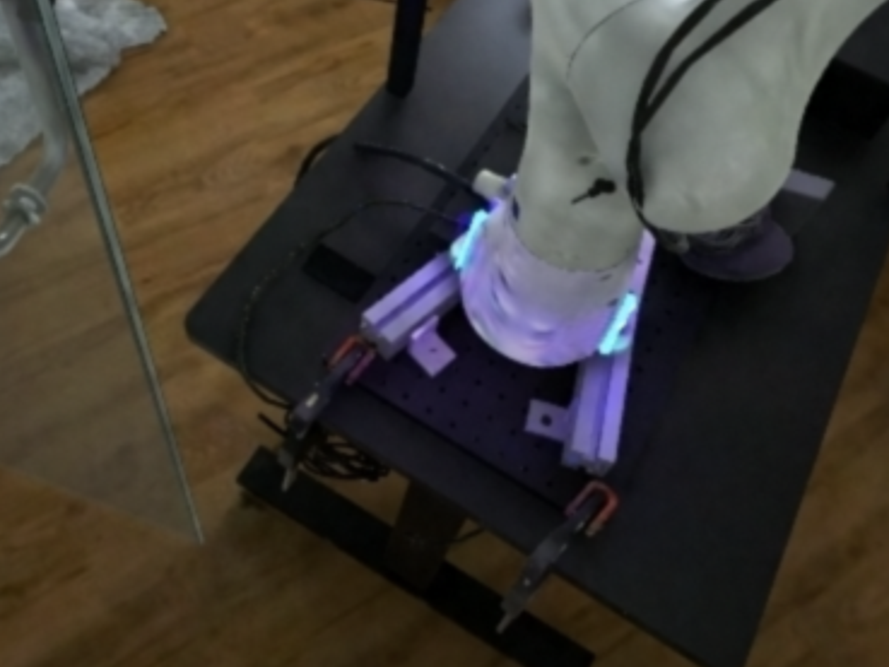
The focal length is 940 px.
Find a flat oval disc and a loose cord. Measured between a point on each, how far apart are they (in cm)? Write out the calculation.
Flat oval disc: pixel (757, 258), depth ~ 95.5 cm
Loose cord: pixel (379, 150), depth ~ 102.0 cm
Difference in the image plane ~ 40.2 cm
Depth difference = 102.0 - 95.5 = 6.5 cm
Total distance = sqrt(difference in the image plane**2 + depth difference**2) = sqrt(40.2**2 + 6.5**2) = 40.7 cm
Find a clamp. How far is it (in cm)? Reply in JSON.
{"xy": [536, 559], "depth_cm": 78.0}
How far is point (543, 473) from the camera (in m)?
0.858
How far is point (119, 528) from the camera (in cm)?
152.2
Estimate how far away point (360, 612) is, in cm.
148.6
